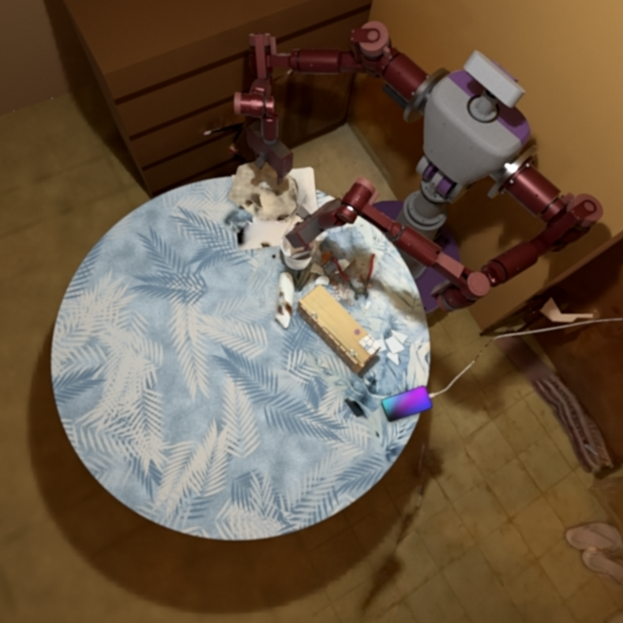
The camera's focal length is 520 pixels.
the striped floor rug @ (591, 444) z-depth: 2.37 m
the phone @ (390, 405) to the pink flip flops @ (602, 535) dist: 1.39 m
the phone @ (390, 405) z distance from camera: 1.63 m
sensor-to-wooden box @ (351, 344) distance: 1.58 m
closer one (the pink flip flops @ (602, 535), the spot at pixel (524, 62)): The spot at pixel (524, 62)
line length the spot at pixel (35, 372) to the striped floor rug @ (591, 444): 2.50 m
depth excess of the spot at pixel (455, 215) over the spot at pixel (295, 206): 0.47 m
